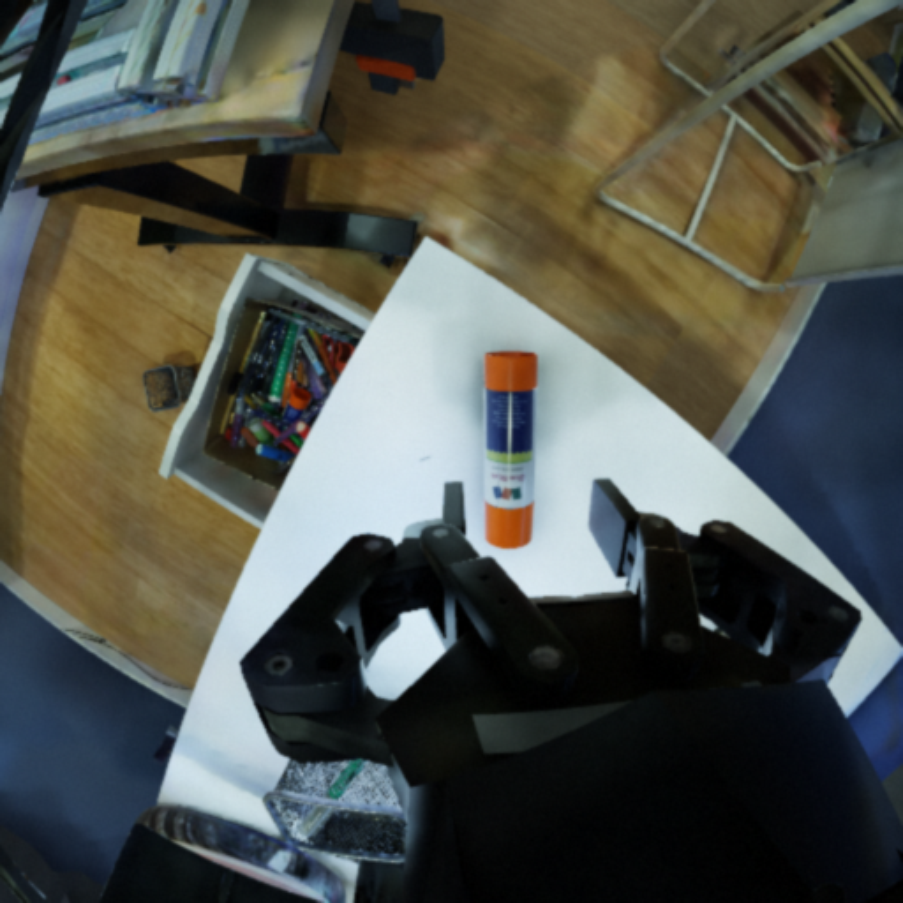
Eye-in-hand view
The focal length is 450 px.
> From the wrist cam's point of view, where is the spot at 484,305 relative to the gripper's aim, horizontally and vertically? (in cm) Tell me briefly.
1.2 centimetres left and 7.3 centimetres up to line up with the spot at 484,305.
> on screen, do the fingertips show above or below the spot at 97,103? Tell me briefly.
In the picture, the fingertips are below the spot at 97,103.
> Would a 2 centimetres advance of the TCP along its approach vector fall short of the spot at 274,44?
Yes
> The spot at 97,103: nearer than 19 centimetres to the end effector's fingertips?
No
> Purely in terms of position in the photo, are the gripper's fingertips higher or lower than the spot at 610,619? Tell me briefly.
The gripper's fingertips are higher in the photo.
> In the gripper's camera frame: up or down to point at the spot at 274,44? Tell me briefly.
Looks like up.
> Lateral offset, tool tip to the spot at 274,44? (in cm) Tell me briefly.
About 11.4 centimetres left.
